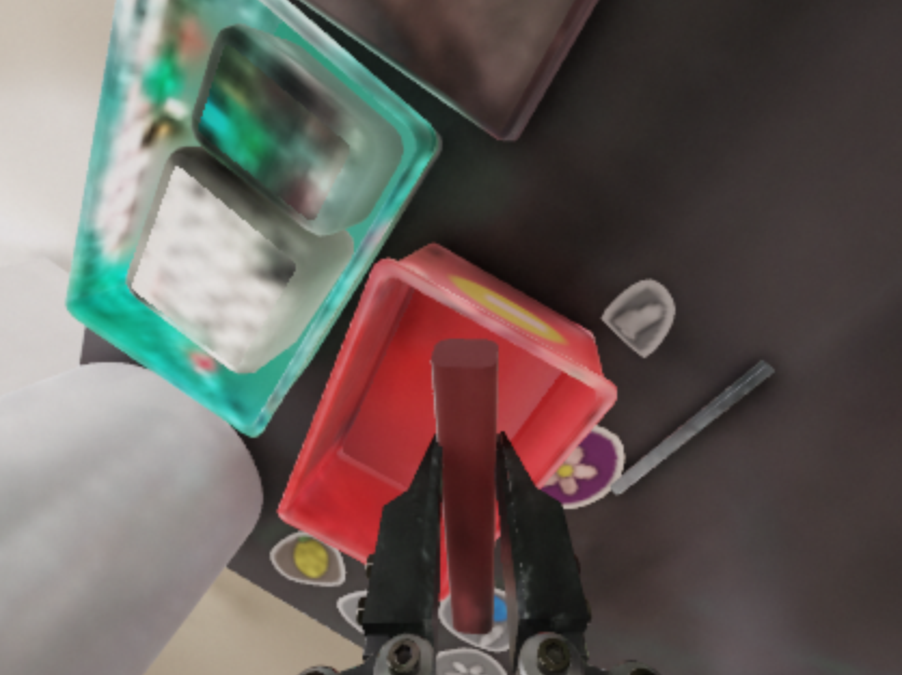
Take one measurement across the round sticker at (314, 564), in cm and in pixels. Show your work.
Real size ~ 5.4 cm
Edges: (276, 543), (342, 580)
Size in pixels = sqrt((342 - 276)**2 + (580 - 543)**2) = 76 px
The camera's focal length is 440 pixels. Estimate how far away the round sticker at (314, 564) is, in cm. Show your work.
Distance = focal length * real size / size in pixels = 440 * 5.4 / 76 = 31.3 cm
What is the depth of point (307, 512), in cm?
22.0
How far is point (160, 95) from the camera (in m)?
0.15
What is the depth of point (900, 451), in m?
0.19
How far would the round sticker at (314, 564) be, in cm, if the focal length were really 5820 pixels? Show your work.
Distance = focal length * real size / size in pixels = 5820 * 5.4 / 76 = 413.5 cm
